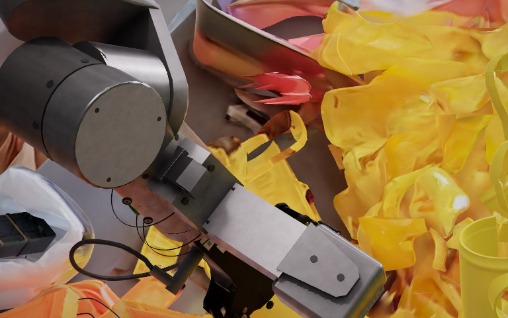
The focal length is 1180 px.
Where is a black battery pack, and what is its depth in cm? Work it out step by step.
Pixel: (36, 232)
Edges: (25, 212), (28, 254)
Apparent span = sqrt((28 - 25)^2 + (254 - 212)^2) = 42 px
Real span: about 3.8 cm
Depth = focal length * real span / apparent span = 1180 * 3.8 / 42 = 106.8 cm
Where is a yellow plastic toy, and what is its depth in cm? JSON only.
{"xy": [278, 122], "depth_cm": 113.8}
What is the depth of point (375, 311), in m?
1.07
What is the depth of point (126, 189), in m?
0.67
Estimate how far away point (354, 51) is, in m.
1.15
